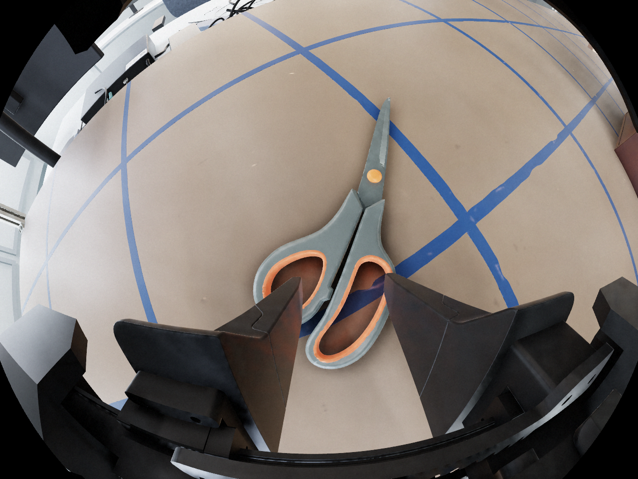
Point (393, 48) is how far from the camera?
Answer: around 19.2cm
Based on this photo, what's the distance between point (297, 226) and point (158, 114)?
Answer: around 23.2cm
Do you think point (297, 226) or point (262, 24) is closer to the camera?
Answer: point (297, 226)
Point (170, 233) — depth?
Answer: around 16.3cm
